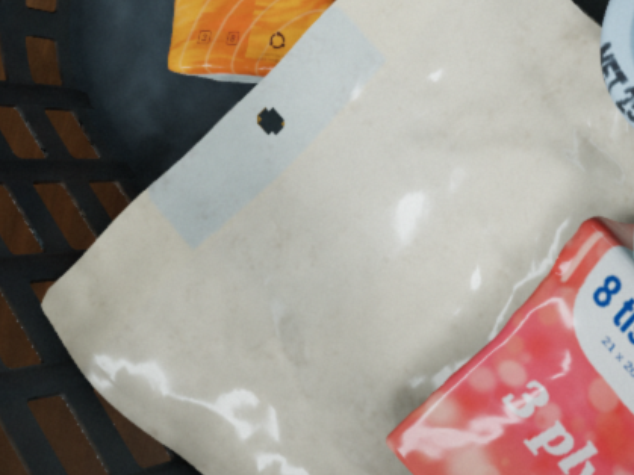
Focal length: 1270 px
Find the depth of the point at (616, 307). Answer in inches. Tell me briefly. The depth of the point at (616, 307) is 10.3 inches.
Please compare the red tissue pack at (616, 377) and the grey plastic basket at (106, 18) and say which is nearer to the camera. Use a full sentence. Of the red tissue pack at (616, 377) and the grey plastic basket at (106, 18), nearest the camera position is the red tissue pack.
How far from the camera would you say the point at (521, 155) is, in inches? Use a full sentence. The range from the camera to the point at (521, 155) is 11.7 inches.
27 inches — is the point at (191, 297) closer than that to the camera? yes
